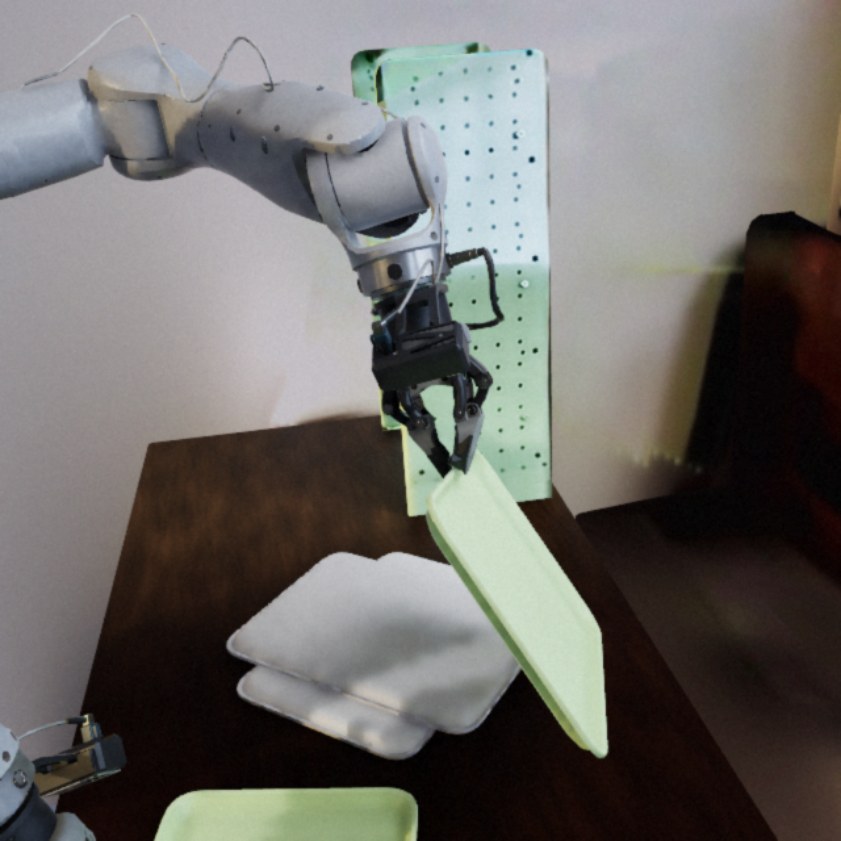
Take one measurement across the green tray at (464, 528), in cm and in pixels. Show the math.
Actual size ≈ 22.0 cm
Edges: (444, 477), (605, 711)
Apparent size = √((605 − 444)² + (711 − 477)²) = 284 px
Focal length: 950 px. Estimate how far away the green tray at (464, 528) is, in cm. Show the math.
Distance from the camera = focal length × actual size ÷ apparent size = 950 × 22.0 ÷ 284 = 73.6 cm
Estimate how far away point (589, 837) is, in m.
0.780
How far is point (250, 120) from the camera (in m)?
0.798
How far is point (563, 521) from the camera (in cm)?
125.0
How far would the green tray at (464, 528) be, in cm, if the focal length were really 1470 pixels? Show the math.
Distance from the camera = focal length × actual size ÷ apparent size = 1470 × 22.0 ÷ 284 = 113.9 cm
